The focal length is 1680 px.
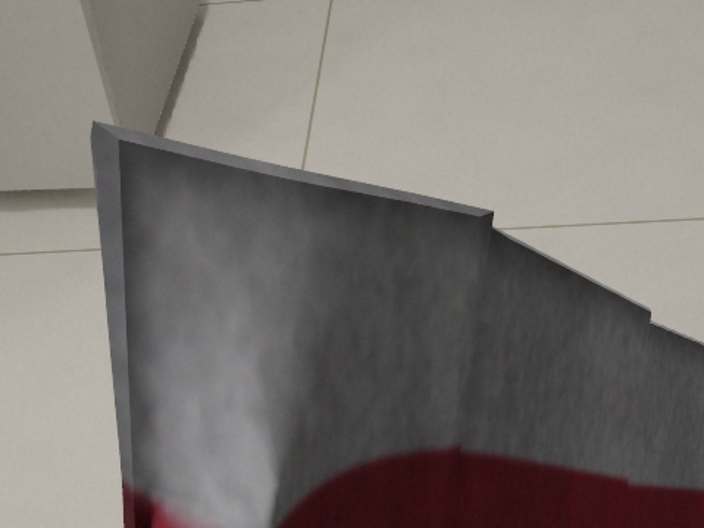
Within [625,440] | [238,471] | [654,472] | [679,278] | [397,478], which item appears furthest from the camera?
[679,278]

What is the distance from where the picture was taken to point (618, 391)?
0.840 ft

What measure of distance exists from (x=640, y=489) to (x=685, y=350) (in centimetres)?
3.6

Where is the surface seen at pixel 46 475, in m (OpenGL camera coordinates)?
(-0.353, -0.244, -1.930)

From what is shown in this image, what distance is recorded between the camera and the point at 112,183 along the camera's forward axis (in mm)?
146

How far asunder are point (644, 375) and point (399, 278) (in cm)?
10.9

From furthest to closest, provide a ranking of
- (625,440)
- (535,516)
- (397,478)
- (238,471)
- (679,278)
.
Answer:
(679,278), (625,440), (535,516), (397,478), (238,471)

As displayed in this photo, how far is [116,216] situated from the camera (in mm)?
145

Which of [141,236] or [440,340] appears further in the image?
[440,340]

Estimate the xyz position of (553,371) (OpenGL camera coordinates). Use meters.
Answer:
(0.027, -0.015, -0.229)

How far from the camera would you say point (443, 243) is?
0.613 feet

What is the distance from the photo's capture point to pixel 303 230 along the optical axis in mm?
162

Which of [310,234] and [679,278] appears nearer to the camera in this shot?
[310,234]

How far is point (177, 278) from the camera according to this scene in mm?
149

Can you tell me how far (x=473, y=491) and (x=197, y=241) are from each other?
0.225 ft

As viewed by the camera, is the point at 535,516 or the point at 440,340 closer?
the point at 440,340

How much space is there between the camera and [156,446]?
0.14 m

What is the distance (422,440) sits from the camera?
187 millimetres

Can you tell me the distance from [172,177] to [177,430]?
2.3 cm

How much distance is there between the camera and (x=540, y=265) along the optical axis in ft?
0.72

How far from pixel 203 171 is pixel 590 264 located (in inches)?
76.90

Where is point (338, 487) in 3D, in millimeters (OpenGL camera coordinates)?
(-1, -22, -166)

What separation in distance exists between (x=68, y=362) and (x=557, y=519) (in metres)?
1.88
